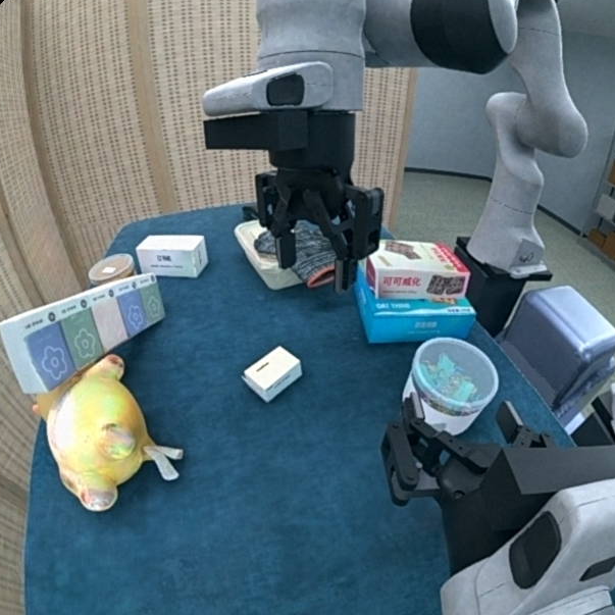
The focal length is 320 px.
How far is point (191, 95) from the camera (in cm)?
80.3
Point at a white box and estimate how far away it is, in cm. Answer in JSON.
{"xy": [193, 255], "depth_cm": 51.5}
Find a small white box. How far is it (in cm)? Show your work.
Position in the image: (274, 376)
Opposite edges: (262, 359), (285, 387)
Size in pixels = √((285 − 262)² + (387 − 359)²) = 36 px
Real size ≈ 4.4 cm
Depth = focal length × real size ÷ size in pixels = 320 × 4.4 ÷ 36 = 39.1 cm
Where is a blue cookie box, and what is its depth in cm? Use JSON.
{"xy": [403, 323], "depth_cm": 42.6}
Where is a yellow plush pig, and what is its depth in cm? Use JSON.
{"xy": [81, 412], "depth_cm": 21.4}
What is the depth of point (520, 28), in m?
0.30
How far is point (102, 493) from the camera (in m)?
0.20
